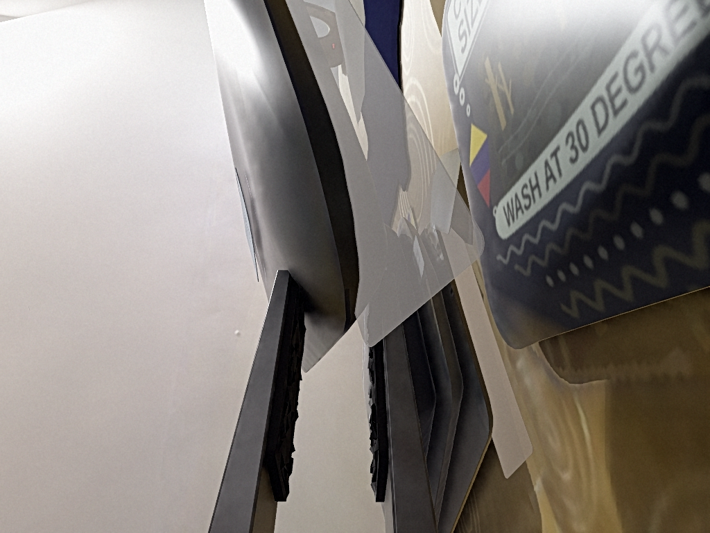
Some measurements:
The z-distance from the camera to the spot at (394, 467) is 86 millimetres.
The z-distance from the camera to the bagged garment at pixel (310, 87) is 109 millimetres.
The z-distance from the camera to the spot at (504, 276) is 205 millimetres.
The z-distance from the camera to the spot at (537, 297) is 182 millimetres.
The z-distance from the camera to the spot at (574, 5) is 136 millimetres.
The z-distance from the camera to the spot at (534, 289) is 182 millimetres.
